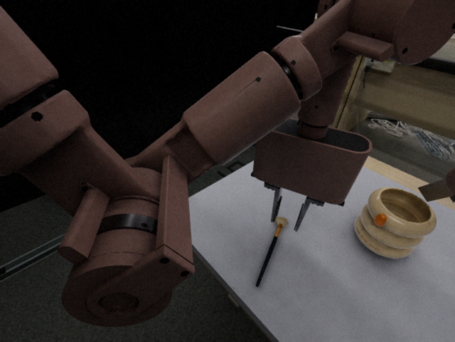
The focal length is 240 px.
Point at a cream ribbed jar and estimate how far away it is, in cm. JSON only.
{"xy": [404, 221], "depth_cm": 38.6}
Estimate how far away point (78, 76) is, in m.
1.17
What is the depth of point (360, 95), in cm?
175.6
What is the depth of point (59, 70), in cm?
112.6
